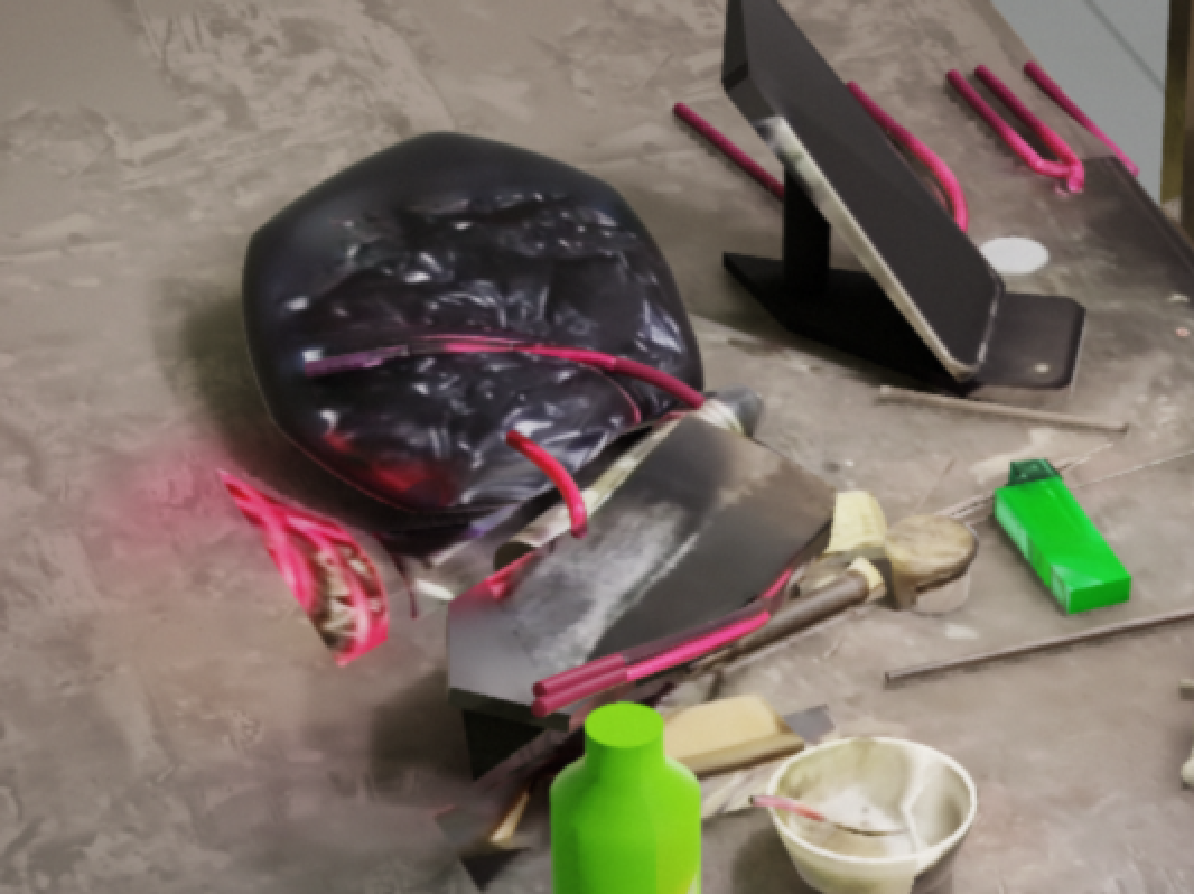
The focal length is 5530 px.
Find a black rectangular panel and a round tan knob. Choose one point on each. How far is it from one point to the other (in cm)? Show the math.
Black rectangular panel: at (798, 104), depth ≈ 198.5 cm
Round tan knob: at (924, 579), depth ≈ 188.5 cm
Difference across the image ≈ 17.3 cm
Depth difference = 198.5 − 188.5 = 10.0 cm
Total distance = √(difference across the image² + depth difference²) = √(17.3² + 10.0²) = 20.0 cm
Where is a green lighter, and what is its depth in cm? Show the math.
Position in the image: (1065, 541)
Opposite edges: (1028, 562), (1088, 517)
Size in the image = √((1088 − 1028)² + (562 − 517)²) = 75 px
Actual size ≈ 2.7 cm
Distance from the camera = focal length × actual size ÷ size in the image = 5530 × 2.7 ÷ 75 = 199.1 cm
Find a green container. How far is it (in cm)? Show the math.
Position in the image: (605, 801)
Opposite edges: (551, 799), (701, 799)
Size in the image = 701 − 551 = 150 px
Actual size ≈ 4.5 cm
Distance from the camera = focal length × actual size ÷ size in the image = 5530 × 4.5 ÷ 150 = 165.9 cm
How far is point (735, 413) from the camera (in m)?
1.959
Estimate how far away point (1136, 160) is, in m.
3.622
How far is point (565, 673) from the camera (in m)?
1.748
